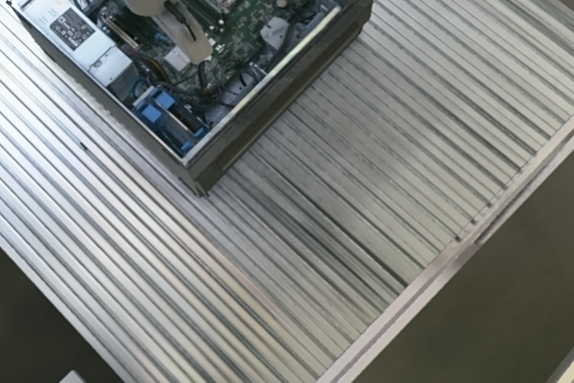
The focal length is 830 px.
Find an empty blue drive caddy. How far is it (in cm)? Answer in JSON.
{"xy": [148, 114], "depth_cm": 132.8}
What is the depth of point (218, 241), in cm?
141.5
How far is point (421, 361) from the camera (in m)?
2.099
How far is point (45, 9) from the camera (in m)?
1.401
